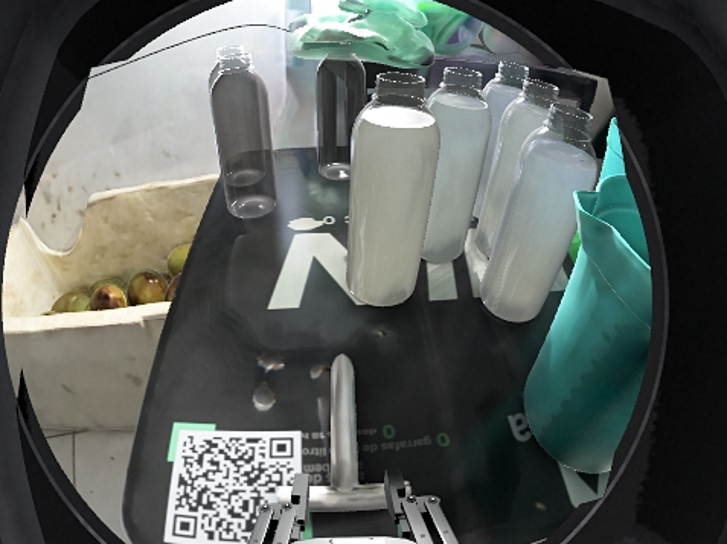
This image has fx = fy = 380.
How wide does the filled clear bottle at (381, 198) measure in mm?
about 65 millimeters
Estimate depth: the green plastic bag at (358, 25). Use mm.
about 427 millimeters
